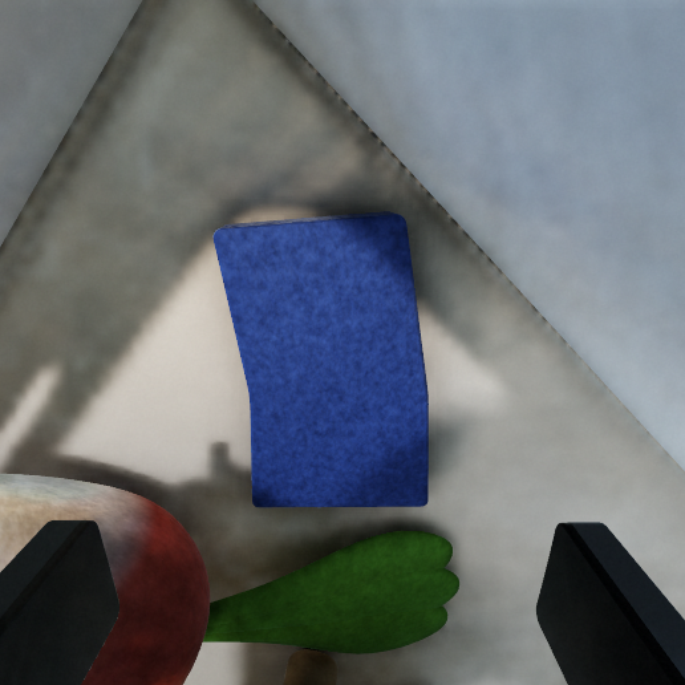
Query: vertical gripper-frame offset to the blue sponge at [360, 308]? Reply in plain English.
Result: Looks like 3.0 cm up.
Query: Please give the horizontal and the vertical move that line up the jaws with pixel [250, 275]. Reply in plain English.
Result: Translate 2.0 cm left and 4.0 cm up.
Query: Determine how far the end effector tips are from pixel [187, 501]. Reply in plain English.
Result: My estimate: 9.8 cm.
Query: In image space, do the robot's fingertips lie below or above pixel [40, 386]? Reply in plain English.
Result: In the picture, the robot's fingertips are below pixel [40, 386].
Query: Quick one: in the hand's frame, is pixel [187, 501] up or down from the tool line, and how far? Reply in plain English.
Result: Move the gripper 4.6 cm down.
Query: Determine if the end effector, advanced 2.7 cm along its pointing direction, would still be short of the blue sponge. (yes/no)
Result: Yes.
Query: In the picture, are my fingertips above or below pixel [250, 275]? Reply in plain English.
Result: In the picture, the fingertips are below pixel [250, 275].
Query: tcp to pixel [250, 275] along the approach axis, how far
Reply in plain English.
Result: About 5.1 cm, forward only.
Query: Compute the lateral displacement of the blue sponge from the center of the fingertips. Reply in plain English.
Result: From here, 0.9 cm right.
